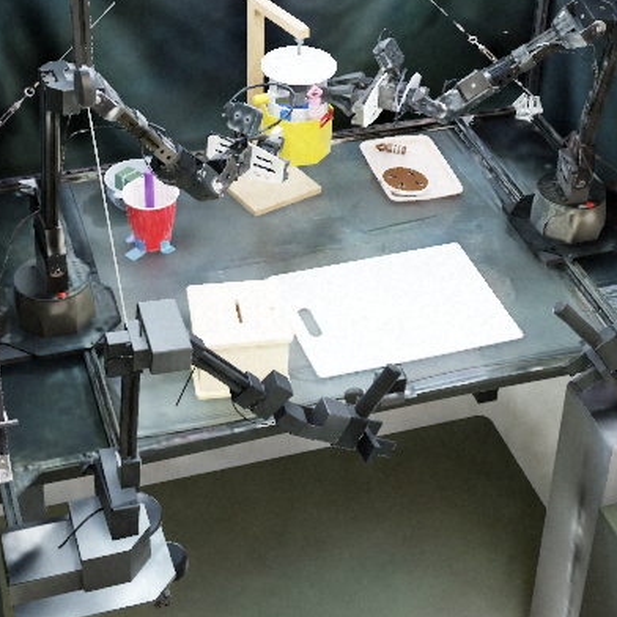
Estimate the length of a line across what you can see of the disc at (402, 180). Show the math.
Physical span ≈ 10.4 cm
Edges: (379, 180), (431, 180)
Span in pixels = 431 − 379 = 52 px
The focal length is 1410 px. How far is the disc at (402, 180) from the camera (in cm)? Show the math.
Distance from the camera = focal length × physical span ÷ span in pixels = 1410 × 10.4 ÷ 52 = 282.0 cm
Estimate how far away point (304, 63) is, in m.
2.460
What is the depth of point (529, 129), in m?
2.927
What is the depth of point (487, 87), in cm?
236.4
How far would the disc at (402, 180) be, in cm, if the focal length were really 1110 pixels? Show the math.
Distance from the camera = focal length × physical span ÷ span in pixels = 1110 × 10.4 ÷ 52 = 222.0 cm
